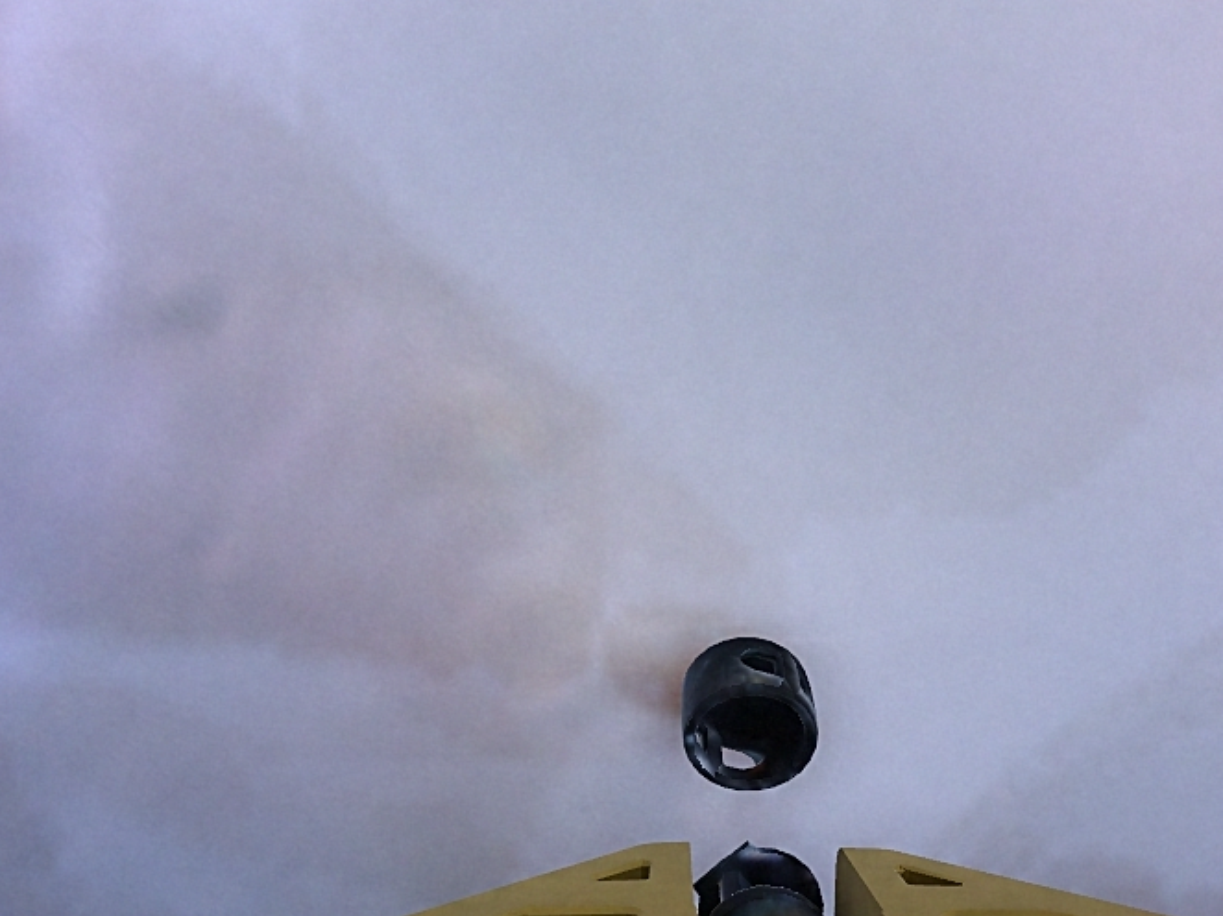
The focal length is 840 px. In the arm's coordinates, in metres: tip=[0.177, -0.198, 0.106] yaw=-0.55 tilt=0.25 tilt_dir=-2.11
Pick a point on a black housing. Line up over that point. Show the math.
Black housing: pixel (780, 719)
Spot straight below the gripper: (749, 787)
Offset right in the picture ≈ 0.004 m
Offset up in the picture ≈ 0.003 m
Picture right, in the arm's axes = (cos(yaw), sin(yaw)) = (cos(-0.55), sin(-0.55)) = (0.853, -0.523)
Picture up, in the arm's axes = (-sin(yaw), cos(yaw)) = (0.523, 0.853)
Move = offset right × picture right + offset up × picture up = 0.004 × (0.853, -0.523) + 0.003 × (0.523, 0.853) = (0.005, 0.000) m
Target = tip + move = (0.177, -0.198) + (0.005, 0.000) = (0.182, -0.198) m
Length of the move = √(0.005² + 0.000²) = 0.005 m
Lined up to begin with (within 0.02 m)? 0.005 < 0.02, so yes
